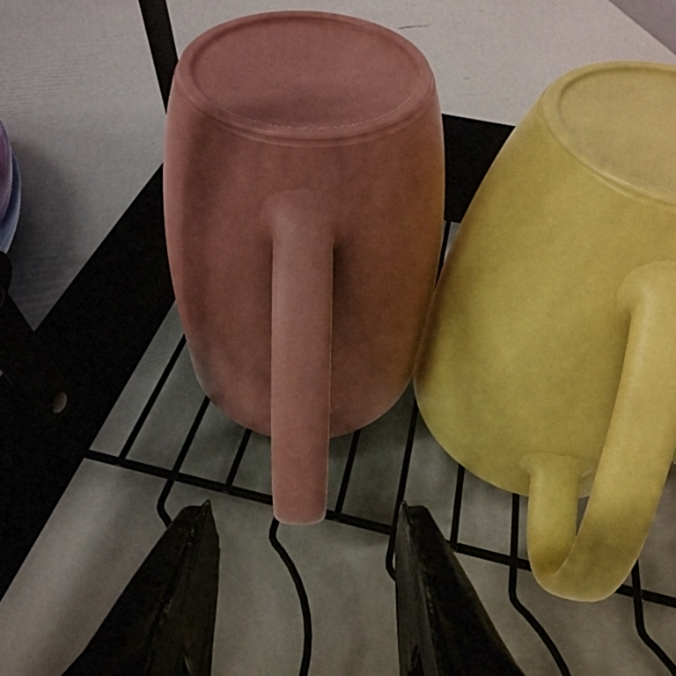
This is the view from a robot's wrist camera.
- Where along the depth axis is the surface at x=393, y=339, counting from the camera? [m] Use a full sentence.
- From the lens, the surface at x=393, y=339 is about 0.154 meters away.
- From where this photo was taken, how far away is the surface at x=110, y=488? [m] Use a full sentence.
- Along the camera's viewing axis, the surface at x=110, y=488 is 0.197 meters out.
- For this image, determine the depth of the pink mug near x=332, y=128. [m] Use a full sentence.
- The camera sees the pink mug near x=332, y=128 at a depth of 0.110 meters.
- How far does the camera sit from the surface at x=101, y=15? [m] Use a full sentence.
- From the lens, the surface at x=101, y=15 is about 0.421 meters away.
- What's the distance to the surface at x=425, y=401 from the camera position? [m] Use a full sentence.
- The distance from the camera to the surface at x=425, y=401 is 0.182 meters.
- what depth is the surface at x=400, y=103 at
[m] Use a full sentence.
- The photo places the surface at x=400, y=103 at a depth of 0.120 meters.
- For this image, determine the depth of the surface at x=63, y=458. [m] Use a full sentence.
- The surface at x=63, y=458 has a depth from the camera of 0.170 meters.
